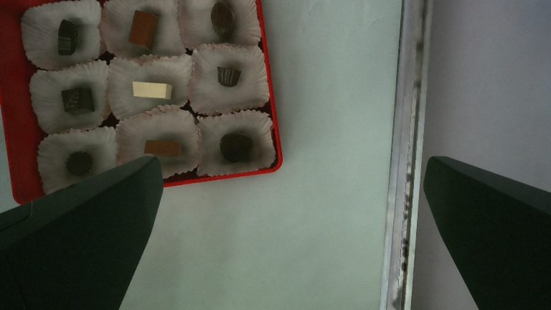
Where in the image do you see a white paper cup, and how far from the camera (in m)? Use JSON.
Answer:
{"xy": [166, 73], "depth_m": 0.389}

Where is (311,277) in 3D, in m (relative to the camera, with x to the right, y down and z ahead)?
(0.039, 0.133, 0.391)

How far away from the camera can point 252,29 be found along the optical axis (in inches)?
15.13

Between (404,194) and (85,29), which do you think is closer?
(85,29)

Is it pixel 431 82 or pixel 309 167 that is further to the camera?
pixel 431 82

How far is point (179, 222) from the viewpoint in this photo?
390 mm

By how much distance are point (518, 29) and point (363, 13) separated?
0.516ft

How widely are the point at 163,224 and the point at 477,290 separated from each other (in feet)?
1.170

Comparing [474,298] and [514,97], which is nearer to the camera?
[474,298]

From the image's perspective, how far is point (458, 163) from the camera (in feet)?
0.289

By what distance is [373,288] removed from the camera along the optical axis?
0.391 m

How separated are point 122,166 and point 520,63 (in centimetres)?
29.8

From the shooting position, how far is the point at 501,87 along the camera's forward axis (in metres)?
0.292

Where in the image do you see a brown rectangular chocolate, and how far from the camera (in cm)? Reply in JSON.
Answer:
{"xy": [140, 31], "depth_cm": 36.9}

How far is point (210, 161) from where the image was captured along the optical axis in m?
0.387

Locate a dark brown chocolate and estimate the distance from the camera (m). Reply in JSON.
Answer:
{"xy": [225, 79], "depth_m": 0.367}

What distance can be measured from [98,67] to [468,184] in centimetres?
38.9

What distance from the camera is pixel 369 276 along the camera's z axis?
15.40 inches

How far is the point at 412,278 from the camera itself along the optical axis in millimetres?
439

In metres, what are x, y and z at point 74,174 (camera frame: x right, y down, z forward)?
(-0.204, 0.019, 0.365)
